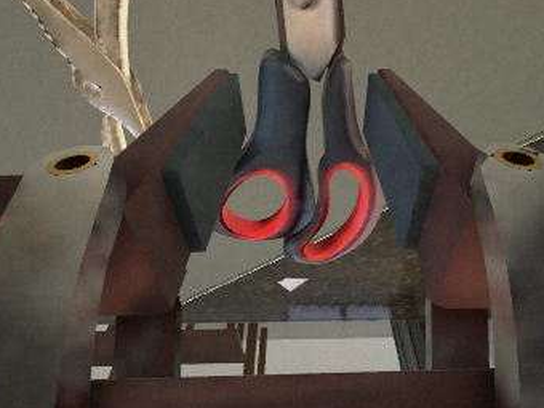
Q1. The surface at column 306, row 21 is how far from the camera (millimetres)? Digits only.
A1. 86

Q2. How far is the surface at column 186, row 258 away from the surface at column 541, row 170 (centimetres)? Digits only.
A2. 6.0

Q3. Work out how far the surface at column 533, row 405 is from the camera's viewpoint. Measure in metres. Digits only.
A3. 0.015

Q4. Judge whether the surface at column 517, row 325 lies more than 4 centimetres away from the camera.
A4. No.

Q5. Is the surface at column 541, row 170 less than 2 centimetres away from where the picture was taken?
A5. No.

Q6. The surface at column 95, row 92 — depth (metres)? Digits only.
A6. 0.157

